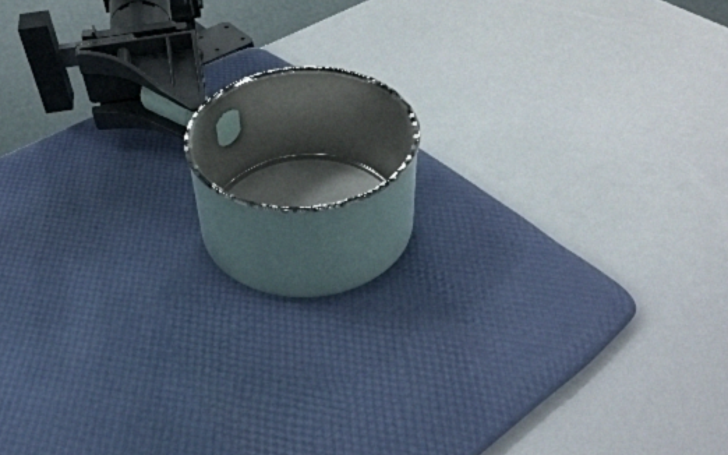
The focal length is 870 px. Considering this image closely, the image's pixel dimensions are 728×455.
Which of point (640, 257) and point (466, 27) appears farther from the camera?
point (466, 27)

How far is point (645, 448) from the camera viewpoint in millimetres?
558

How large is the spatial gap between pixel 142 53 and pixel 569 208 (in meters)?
0.373

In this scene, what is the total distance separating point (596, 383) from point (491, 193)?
198 millimetres

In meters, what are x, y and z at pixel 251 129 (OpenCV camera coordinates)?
(-0.092, -0.081, 0.707)

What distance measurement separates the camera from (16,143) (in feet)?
6.670

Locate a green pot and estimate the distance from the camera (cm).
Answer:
(271, 162), 73.5 cm

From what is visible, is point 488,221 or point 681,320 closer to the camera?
point 681,320

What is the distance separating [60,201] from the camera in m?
0.710

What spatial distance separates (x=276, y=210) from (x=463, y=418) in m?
0.177

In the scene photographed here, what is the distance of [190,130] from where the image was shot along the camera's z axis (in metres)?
0.628

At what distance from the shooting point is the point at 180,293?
634 mm

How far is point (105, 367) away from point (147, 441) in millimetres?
70

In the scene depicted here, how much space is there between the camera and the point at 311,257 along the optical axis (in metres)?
0.599

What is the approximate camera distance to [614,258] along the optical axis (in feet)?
2.224

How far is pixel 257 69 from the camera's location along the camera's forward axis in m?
0.852

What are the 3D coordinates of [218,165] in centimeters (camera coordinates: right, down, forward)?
(-11.8, -5.0, 69.4)

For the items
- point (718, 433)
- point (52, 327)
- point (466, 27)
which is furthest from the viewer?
point (466, 27)
